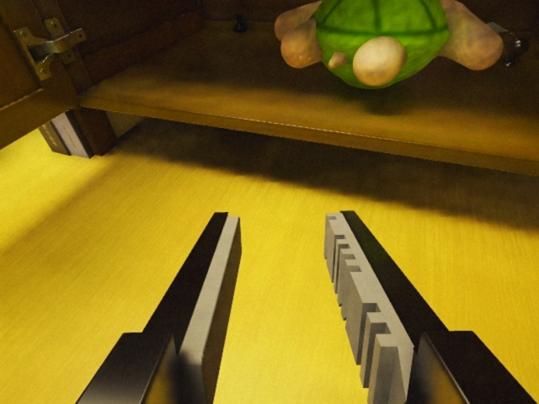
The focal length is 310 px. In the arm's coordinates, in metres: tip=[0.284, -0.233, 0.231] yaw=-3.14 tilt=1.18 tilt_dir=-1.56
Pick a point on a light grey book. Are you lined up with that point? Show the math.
Light grey book: pixel (73, 135)
Spot straight below the gripper: below the picture
Offset right in the picture ≈ -0.280 m
Offset up in the picture ≈ 0.317 m
Picture right, in the arm's axes = (cos(yaw), sin(yaw)) = (cos(-3.14), sin(-3.14)) = (-1.000, -0.002)
Picture up, in the arm's axes = (-sin(yaw), cos(yaw)) = (0.002, -1.000)
Move = offset right · picture right + offset up · picture up = -0.280 · (-1.000, -0.002) + 0.317 · (0.002, -1.000) = (0.281, -0.316) m
Goal = tip + move = (0.284, -0.233) + (0.281, -0.316) = (0.565, -0.549) m
Distance to move = √(0.281² + (-0.316)²) = 0.423 m
Lined up (within 0.02 m)? 0.423 ≥ 0.02, so no
